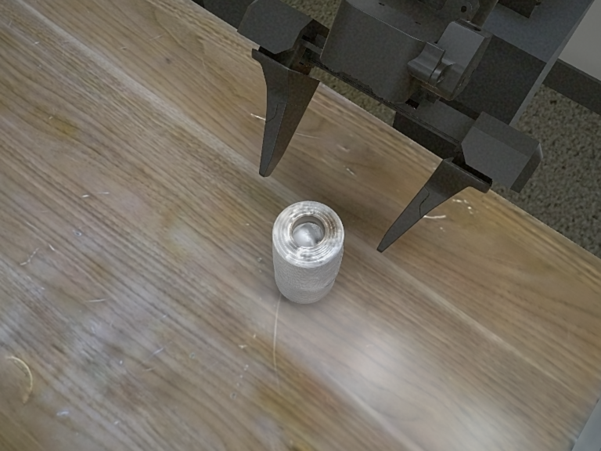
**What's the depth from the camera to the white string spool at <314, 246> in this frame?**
~35.8 centimeters

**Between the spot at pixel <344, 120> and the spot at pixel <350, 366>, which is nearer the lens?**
the spot at pixel <350, 366>

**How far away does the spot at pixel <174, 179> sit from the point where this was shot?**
~49.2 centimeters

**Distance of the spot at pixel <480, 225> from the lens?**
~47.0 centimeters

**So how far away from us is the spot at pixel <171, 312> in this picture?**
~44.8 centimeters

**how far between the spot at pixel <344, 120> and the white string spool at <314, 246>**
~19.2 centimeters

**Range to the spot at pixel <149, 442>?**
~41.1 centimeters

